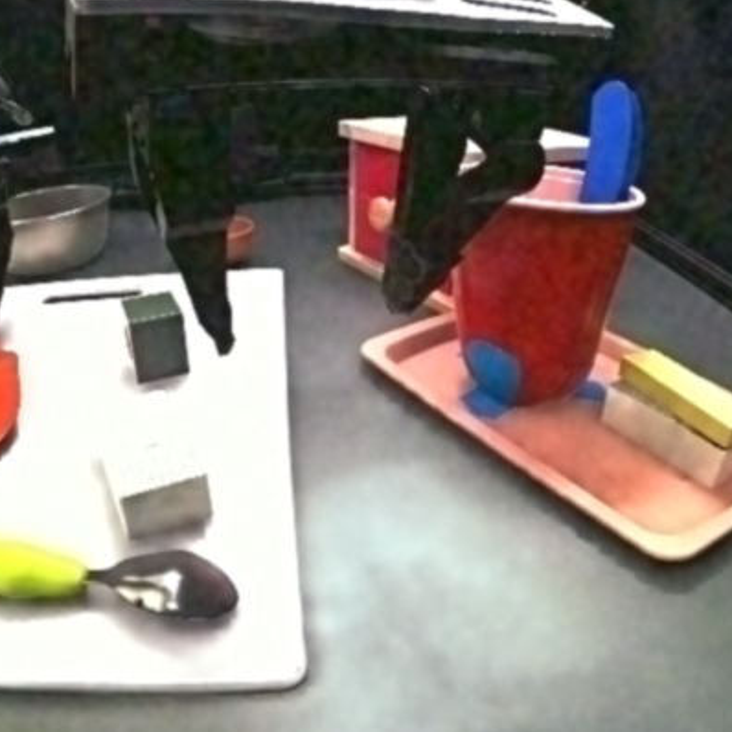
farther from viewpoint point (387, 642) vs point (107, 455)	point (107, 455)
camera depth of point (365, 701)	18.8 cm
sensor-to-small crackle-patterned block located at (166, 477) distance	24.2 cm
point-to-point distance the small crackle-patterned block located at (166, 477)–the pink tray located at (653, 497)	20.2 cm
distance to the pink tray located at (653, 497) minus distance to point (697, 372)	-10.9 cm
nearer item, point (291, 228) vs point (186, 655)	point (186, 655)
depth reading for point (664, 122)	57.0 cm
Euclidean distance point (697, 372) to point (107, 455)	33.3 cm
